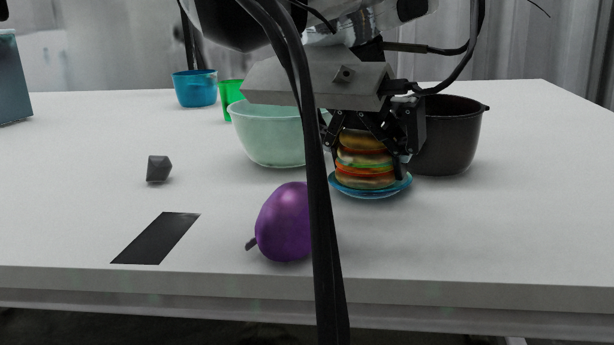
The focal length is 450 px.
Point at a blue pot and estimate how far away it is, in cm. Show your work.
Pixel: (198, 83)
Edge pixels: (174, 88), (217, 88)
Size in the image = 217 − 174 = 43 px
Real size ≈ 9.7 cm
Depth = focal length × real size ÷ size in the image = 450 × 9.7 ÷ 43 = 101.5 cm
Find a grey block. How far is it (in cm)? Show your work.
Pixel: (155, 165)
Edge pixels: (158, 181), (160, 155)
Size in the image = √((160 − 158)² + (181 − 155)²) = 26 px
Real size ≈ 3.3 cm
Depth = focal length × real size ÷ size in the image = 450 × 3.3 ÷ 26 = 57.1 cm
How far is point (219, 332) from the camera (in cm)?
150.0
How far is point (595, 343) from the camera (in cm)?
136.7
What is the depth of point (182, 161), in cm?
67.7
